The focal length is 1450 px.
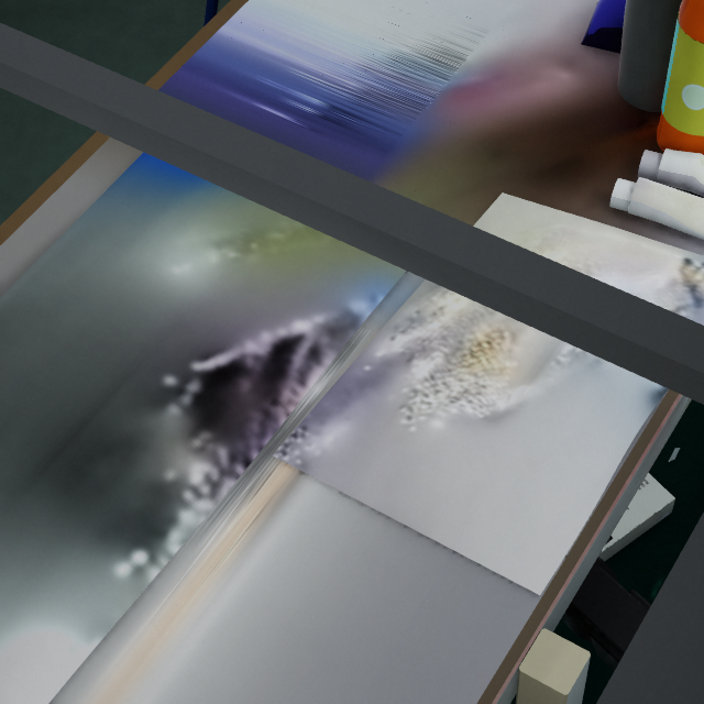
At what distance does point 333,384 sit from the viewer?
1.211m

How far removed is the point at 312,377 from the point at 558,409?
206mm

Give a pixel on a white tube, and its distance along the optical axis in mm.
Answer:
[684,205], 1282 mm

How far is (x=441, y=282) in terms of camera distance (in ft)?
2.591

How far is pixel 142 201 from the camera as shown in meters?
1.325

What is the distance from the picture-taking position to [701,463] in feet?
5.629

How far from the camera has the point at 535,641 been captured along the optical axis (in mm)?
1081

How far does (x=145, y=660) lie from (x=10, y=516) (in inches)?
6.02

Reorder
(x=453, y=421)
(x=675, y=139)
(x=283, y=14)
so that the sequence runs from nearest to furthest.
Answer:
(x=453, y=421), (x=675, y=139), (x=283, y=14)

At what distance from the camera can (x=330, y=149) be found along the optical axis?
137.9 cm

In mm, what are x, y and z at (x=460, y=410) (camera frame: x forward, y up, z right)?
(1158, -47, 87)

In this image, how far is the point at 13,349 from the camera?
3.943ft

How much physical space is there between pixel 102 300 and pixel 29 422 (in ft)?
0.448

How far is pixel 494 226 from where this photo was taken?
1303mm

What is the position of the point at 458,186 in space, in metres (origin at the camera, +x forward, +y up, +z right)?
(1.343, 0.153, 0.098)

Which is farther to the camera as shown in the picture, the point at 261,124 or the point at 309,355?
the point at 261,124

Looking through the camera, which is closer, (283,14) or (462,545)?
(462,545)

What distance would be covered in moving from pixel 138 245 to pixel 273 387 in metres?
0.191
